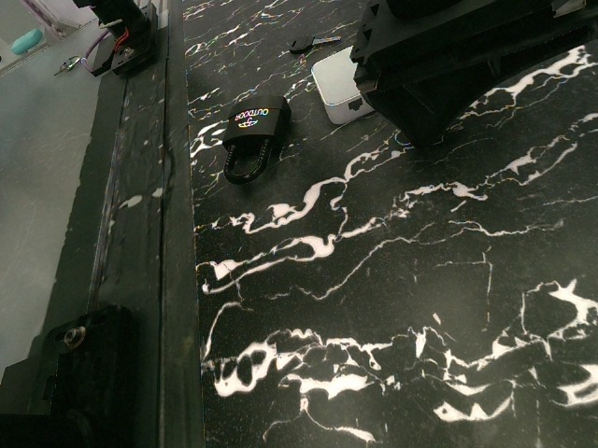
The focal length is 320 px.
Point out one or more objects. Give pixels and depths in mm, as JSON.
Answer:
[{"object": "black padlock", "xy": [247, 128], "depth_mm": 280}, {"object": "key", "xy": [306, 44], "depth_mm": 359}, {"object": "teal block", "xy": [28, 43], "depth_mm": 810}]

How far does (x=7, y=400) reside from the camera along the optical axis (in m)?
0.237

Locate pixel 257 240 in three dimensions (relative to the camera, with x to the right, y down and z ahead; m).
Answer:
(-0.032, 0.013, 0.249)

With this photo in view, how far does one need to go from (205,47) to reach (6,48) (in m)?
0.890

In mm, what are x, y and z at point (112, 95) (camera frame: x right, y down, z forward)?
(-282, -194, 490)

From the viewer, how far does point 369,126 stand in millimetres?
269

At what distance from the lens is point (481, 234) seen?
7.56 inches

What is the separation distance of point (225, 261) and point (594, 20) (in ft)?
0.769

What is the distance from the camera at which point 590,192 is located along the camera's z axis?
183 millimetres

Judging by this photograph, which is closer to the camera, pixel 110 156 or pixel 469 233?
pixel 469 233

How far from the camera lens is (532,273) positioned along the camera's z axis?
0.566 ft

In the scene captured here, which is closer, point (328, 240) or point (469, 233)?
point (469, 233)

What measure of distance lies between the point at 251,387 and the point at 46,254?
0.286 m

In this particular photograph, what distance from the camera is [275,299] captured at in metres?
0.218

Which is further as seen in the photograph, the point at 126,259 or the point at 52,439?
the point at 126,259

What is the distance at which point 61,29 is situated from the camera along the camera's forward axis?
0.758 metres

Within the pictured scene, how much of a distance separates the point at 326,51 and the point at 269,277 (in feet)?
0.848

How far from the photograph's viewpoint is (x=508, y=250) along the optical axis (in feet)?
0.598
